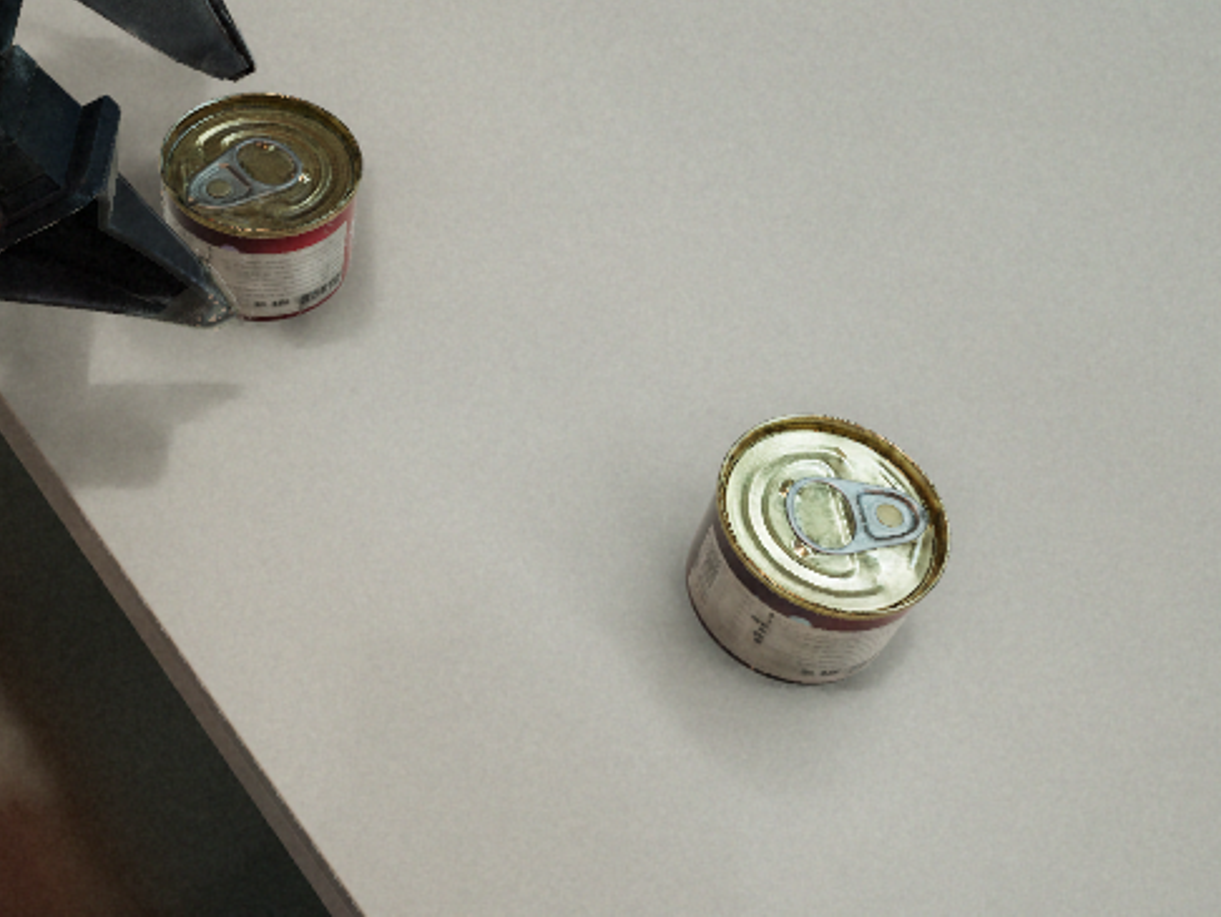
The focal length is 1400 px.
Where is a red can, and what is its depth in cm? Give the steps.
Position in the image: (280, 204)
Endpoints: (260, 92), (260, 321)
Apparent size = 321 - 92 = 229 px
Actual size ≈ 6.5 cm
Depth = focal length × actual size / apparent size = 1400 × 6.5 / 229 = 39.7 cm
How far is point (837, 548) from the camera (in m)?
0.318
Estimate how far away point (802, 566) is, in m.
0.315
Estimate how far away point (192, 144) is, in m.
0.382
